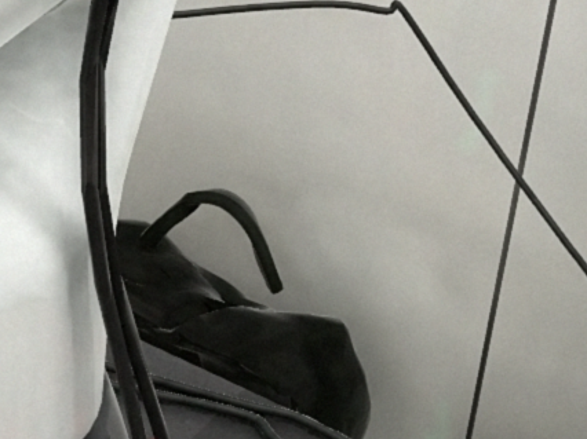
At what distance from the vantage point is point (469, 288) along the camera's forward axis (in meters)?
1.80

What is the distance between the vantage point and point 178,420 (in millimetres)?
1096

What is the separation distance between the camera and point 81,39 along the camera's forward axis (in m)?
0.69

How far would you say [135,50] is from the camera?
2.303 feet

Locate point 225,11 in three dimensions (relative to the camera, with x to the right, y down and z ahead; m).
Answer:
(-0.037, -0.113, 1.291)

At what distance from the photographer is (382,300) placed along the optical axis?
6.062 ft

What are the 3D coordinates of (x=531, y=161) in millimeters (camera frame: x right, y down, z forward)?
(171, -42, 1722)

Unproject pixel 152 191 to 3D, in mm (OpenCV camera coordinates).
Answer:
(-113, -22, 1902)

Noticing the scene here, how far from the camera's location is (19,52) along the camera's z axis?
70.0cm

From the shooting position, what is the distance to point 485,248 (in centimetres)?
177.8

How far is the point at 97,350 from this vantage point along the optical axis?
74.5cm

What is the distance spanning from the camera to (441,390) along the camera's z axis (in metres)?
1.86
